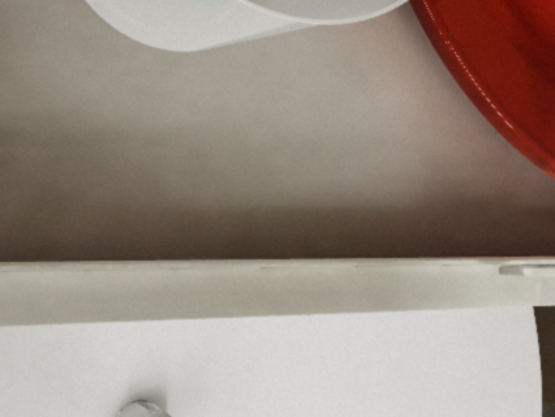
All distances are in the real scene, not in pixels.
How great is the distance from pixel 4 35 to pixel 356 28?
10.6 cm

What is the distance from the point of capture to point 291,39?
11.30 inches

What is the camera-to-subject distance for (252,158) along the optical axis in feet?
0.920

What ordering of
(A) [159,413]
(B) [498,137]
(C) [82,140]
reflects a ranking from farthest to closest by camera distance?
(A) [159,413]
(B) [498,137]
(C) [82,140]

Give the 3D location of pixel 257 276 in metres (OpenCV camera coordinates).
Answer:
(-0.005, 0.017, 0.239)

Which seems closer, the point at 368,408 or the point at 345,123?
the point at 345,123

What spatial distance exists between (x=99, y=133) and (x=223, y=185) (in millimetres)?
39

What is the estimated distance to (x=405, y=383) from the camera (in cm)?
94.0

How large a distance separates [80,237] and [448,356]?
0.751 m

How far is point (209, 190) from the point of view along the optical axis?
0.900 ft

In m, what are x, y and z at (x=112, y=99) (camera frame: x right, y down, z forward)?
(-0.045, -0.030, 0.263)

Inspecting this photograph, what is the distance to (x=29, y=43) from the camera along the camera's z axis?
0.253m

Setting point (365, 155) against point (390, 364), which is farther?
point (390, 364)

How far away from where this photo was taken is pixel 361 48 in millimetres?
297

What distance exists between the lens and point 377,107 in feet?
0.982

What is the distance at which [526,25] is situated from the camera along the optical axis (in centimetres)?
31.9

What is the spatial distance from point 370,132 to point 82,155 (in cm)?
9.0

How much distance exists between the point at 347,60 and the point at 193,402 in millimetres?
597

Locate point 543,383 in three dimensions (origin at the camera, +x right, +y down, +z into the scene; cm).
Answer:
(43.2, 28.4, 158.1)

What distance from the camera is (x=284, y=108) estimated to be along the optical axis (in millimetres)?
285

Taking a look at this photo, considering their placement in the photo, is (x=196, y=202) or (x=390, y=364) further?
(x=390, y=364)

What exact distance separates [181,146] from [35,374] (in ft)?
1.847

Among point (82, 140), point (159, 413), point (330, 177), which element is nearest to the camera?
point (82, 140)
